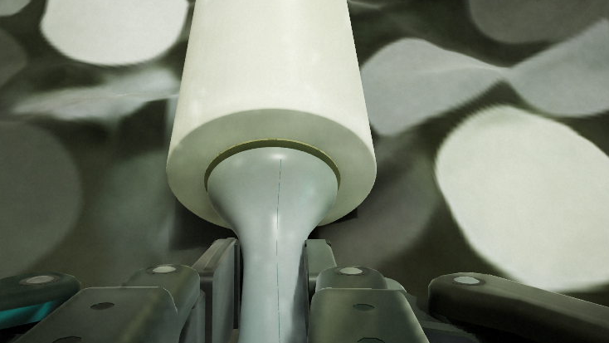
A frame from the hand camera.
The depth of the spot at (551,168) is 7.3 in.
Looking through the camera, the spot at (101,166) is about 7.3 in away.
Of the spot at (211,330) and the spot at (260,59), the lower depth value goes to the spot at (211,330).
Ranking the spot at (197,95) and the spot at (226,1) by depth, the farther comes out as the spot at (226,1).
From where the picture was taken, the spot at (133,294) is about 2.1 in away.
